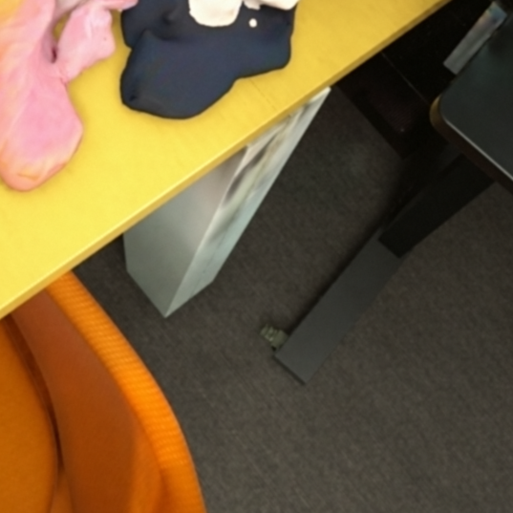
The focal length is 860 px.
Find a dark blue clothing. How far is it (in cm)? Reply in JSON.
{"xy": [162, 56], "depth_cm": 71.4}
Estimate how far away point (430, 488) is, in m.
1.40
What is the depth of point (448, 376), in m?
1.48
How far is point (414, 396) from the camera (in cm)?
145.0
